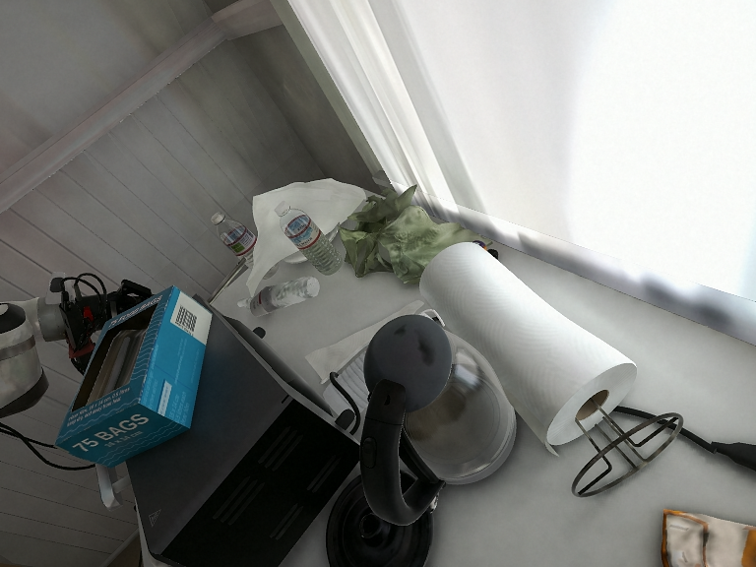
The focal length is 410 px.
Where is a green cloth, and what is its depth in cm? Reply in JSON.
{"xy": [410, 261], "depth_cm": 76.8}
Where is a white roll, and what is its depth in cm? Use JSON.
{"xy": [531, 374], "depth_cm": 43.3}
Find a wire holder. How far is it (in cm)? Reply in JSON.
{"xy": [675, 431], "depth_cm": 40.0}
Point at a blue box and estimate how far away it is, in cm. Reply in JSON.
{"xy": [129, 371], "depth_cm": 54.6}
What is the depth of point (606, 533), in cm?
41.0
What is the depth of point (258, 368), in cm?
50.0
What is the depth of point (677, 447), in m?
0.427
